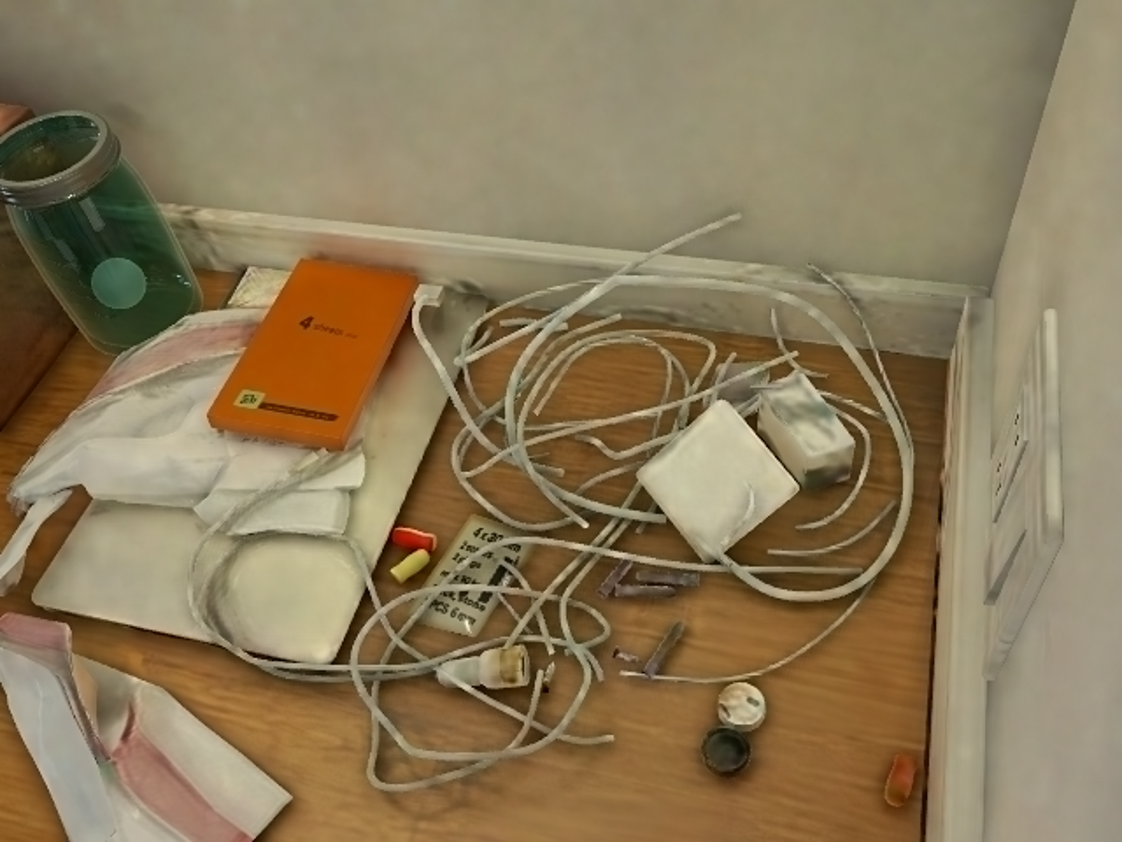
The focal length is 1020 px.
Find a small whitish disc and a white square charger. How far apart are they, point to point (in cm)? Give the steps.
Small whitish disc: at (749, 704), depth ≈ 55.5 cm
White square charger: at (719, 493), depth ≈ 60.5 cm
Difference in the image plane ≈ 11.1 cm
Depth difference = 60.5 − 55.5 = 5.0 cm
Total distance = √(difference in the image plane² + depth difference²) = √(11.1² + 5.0²) = 12.2 cm
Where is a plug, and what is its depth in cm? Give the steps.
Pixel: (488, 670)
Edges: (452, 675), (529, 664)
Span in the image = √((529 − 452)² + (675 − 664)²) = 78 px
True span ≈ 4.4 cm
Depth = focal length × true span ÷ span in the image = 1020 × 4.4 ÷ 78 = 57.5 cm
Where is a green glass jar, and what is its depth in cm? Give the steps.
Pixel: (123, 241)
Edges: (33, 264), (151, 193)
Span in the image = √((151 − 33)² + (264 − 193)²) = 138 px
True span ≈ 9.5 cm
Depth = focal length × true span ÷ span in the image = 1020 × 9.5 ÷ 138 = 70.2 cm
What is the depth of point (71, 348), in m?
0.812
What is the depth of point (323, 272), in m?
0.781
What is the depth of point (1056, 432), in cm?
41.1
